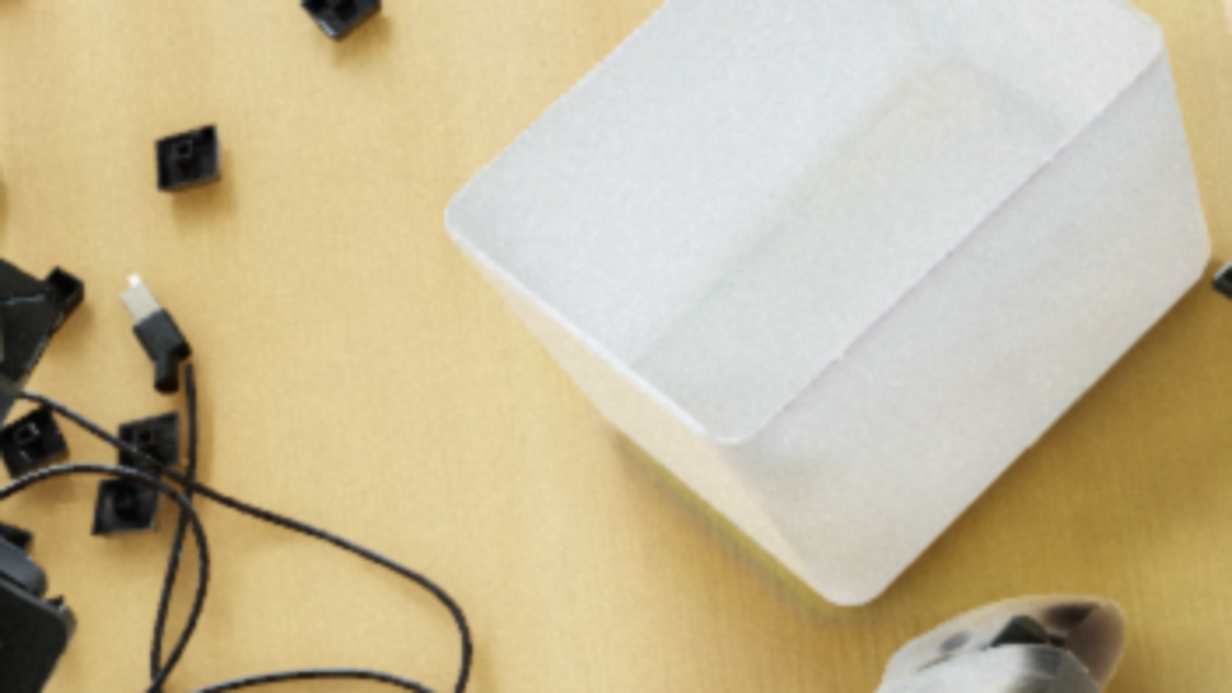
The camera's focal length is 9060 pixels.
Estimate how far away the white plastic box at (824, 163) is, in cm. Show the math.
Actual span ≈ 14.7 cm
Edge pixels: (667, 4), (1066, 409)
Span in pixels = √((1066 − 667)² + (409 − 4)²) = 569 px
Distance from the camera = focal length × actual span ÷ span in pixels = 9060 × 14.7 ÷ 569 = 234.1 cm
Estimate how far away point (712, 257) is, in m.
2.39
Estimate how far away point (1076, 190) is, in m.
2.28
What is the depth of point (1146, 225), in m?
2.31
